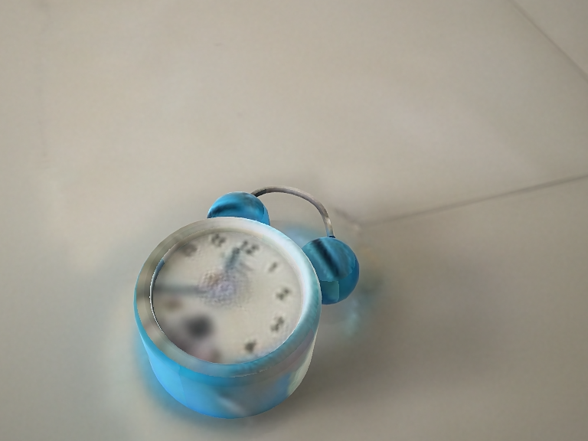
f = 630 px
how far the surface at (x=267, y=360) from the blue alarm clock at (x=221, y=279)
2.3 in.

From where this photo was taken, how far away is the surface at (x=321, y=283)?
14.1 in.

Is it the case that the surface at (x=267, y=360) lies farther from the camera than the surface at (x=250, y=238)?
No.

